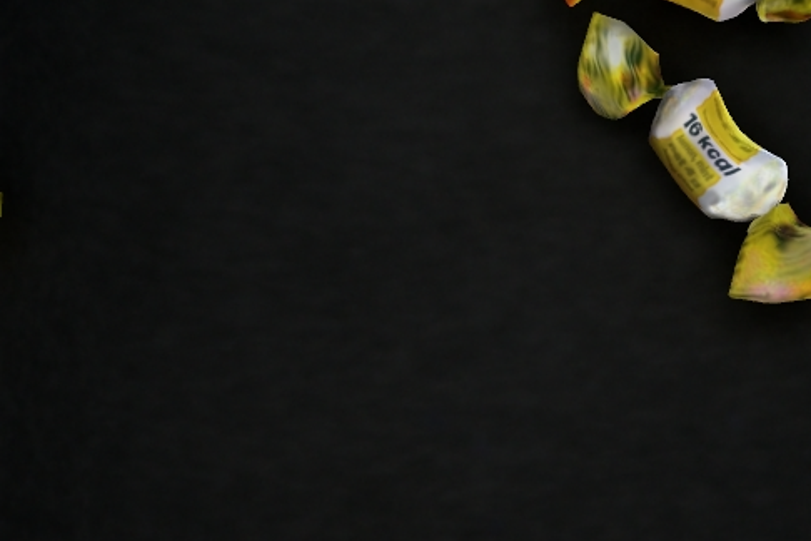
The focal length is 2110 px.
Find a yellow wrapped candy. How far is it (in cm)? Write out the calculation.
Location: (733, 174)
Edges: (599, 13), (808, 298)
Size in the image = √((808 - 599)² + (298 - 13)²) = 353 px
Physical size ≈ 5.9 cm
Depth = focal length · physical size / size in the image = 2110 · 5.9 / 353 = 35.3 cm
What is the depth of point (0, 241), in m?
0.349
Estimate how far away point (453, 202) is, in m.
0.354
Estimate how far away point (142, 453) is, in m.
0.346
